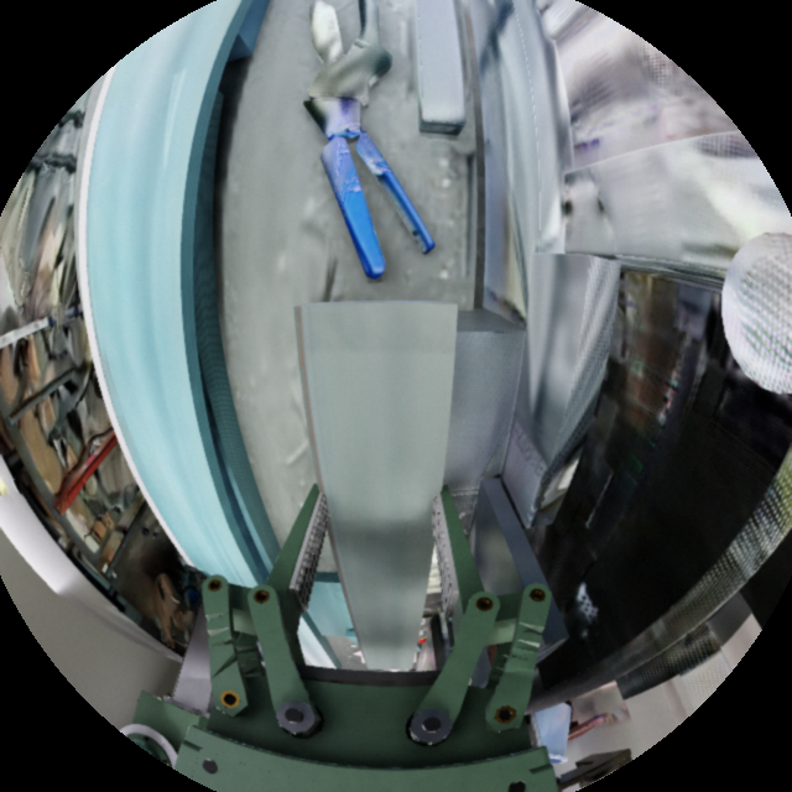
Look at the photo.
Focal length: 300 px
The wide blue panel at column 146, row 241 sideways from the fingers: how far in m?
0.164 to the left

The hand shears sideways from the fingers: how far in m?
0.035 to the left

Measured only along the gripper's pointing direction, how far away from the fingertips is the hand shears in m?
0.071

